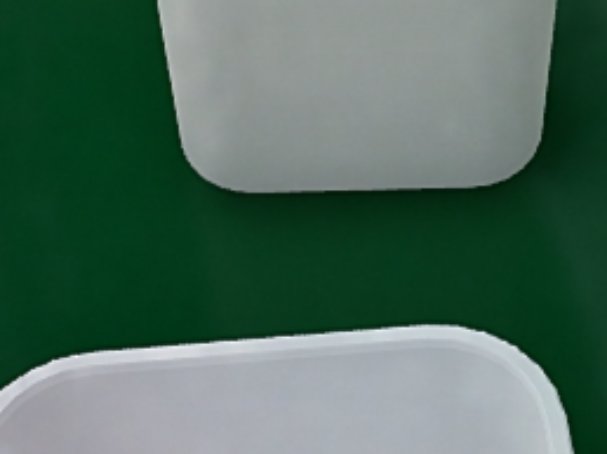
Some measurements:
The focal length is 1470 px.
From where the picture was taken, point 15,142 is about 18.8cm away.
The depth of point 530,335 is 16.5cm.
Comparing point 34,34 with point 90,382, the nearer to the camera is point 90,382.
In this image, the depth of point 161,52 is roughly 19.8cm.
Point 90,274 sits 17.4cm from the camera.
The distance from the camera to point 525,34 is 16.1cm.
